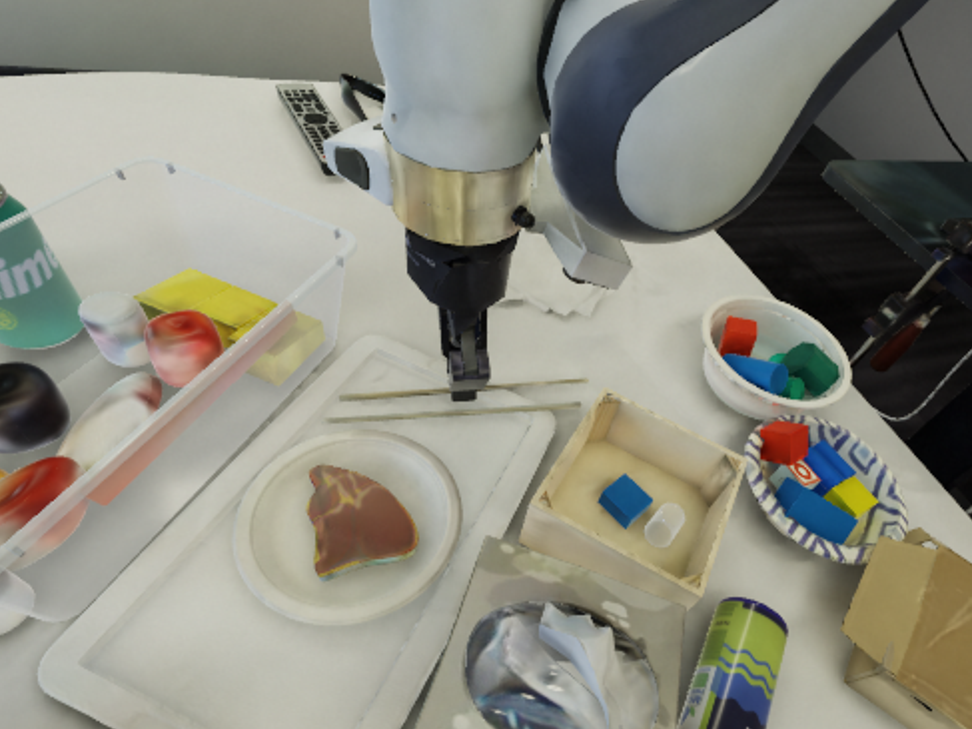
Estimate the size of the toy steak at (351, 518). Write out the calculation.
Physical span ≈ 6.3 cm
Edges: (313, 524), (406, 511)
Apparent span = sqrt((406 - 313)^2 + (524 - 511)^2) = 94 px
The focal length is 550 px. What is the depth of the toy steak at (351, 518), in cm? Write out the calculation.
Depth = focal length * physical span / apparent span = 550 * 6.3 / 94 = 36.9 cm
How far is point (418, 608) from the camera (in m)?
0.379
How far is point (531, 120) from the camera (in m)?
0.298
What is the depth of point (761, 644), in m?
0.363
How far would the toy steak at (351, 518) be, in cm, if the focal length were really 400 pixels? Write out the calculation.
Depth = focal length * physical span / apparent span = 400 * 6.3 / 94 = 26.8 cm
